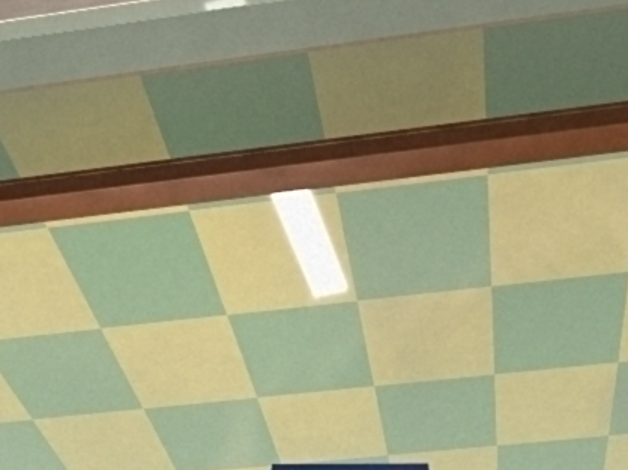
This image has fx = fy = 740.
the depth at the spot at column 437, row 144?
8.9 cm
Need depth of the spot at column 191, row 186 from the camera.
9.4 cm
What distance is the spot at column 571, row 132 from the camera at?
8.7 cm
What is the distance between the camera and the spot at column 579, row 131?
8.7 cm
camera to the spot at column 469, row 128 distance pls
9.1 cm
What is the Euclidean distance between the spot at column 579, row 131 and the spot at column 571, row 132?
0.1 cm
